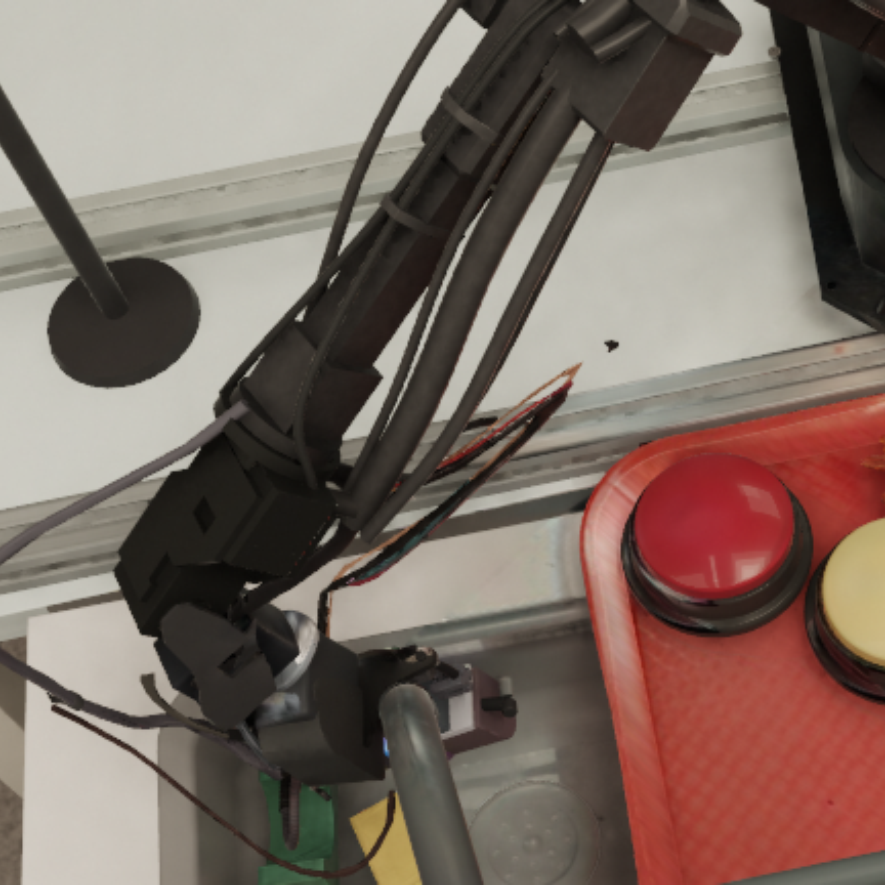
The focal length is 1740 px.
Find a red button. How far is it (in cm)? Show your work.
Position in the image: (726, 578)
Opposite edges: (649, 481), (782, 614)
Apparent size = sqrt((782 - 649)^2 + (614 - 481)^2) = 188 px
Real size: about 8.4 cm
Depth = focal length * real size / apparent size = 1740 * 8.4 / 188 = 77.7 cm
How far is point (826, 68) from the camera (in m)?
0.834
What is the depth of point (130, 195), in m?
0.918
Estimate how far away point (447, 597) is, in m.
0.811
